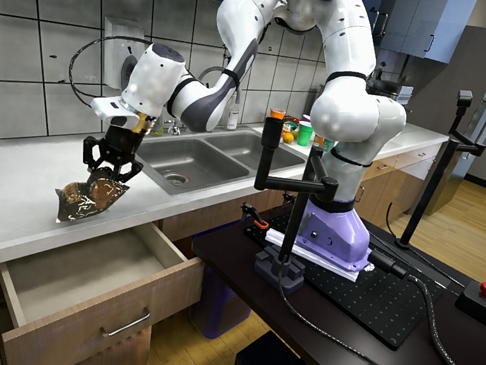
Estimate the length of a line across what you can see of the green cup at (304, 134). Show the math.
Real size ≈ 14.0 cm
Endpoints: (303, 146), (306, 121)
Size in pixels = sqrt((306 - 303)^2 + (146 - 121)^2) = 25 px
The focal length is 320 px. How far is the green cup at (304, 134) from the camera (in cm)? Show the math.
Depth = focal length * real size / size in pixels = 320 * 14.0 / 25 = 179.2 cm
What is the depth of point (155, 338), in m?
1.490
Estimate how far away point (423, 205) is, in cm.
92.0
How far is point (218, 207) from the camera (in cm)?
114.4
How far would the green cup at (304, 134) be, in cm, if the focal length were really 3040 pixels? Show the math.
Depth = focal length * real size / size in pixels = 3040 * 14.0 / 25 = 1702.4 cm
